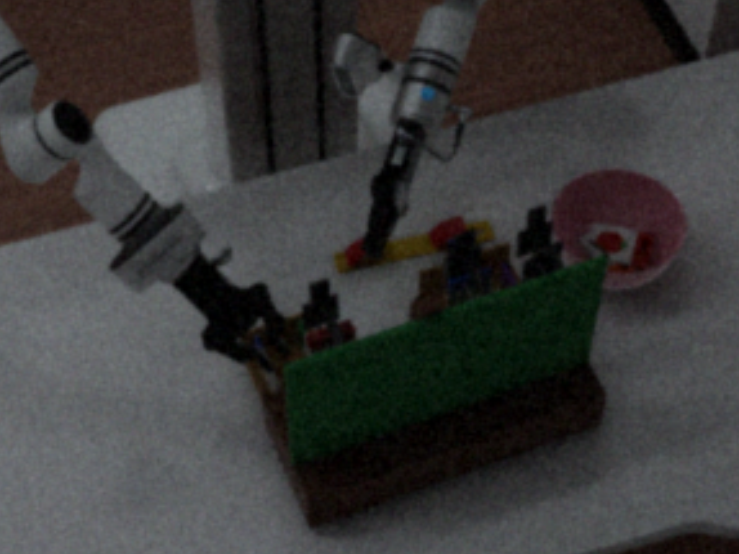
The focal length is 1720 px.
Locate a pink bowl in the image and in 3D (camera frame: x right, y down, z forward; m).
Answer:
(642,210), at (0.313, -0.078, 2.021)

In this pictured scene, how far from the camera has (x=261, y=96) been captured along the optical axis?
231.3cm

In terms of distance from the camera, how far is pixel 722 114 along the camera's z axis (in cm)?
214.3

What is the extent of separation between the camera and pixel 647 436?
1883mm

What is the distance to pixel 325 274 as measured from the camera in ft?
6.577

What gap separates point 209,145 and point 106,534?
0.886 meters

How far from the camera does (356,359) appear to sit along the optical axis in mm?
1667

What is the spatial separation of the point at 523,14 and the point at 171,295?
1462mm

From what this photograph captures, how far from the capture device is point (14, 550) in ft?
5.903

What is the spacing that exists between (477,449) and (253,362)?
269mm

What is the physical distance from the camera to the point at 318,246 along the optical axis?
2028 mm

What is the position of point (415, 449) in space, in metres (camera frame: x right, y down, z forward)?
(0.047, 0.178, 1.797)

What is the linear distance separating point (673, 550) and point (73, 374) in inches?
42.89

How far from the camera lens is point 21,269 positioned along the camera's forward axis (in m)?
2.008

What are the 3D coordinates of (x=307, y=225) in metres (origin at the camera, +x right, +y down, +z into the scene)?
(-0.073, -0.061, 2.045)
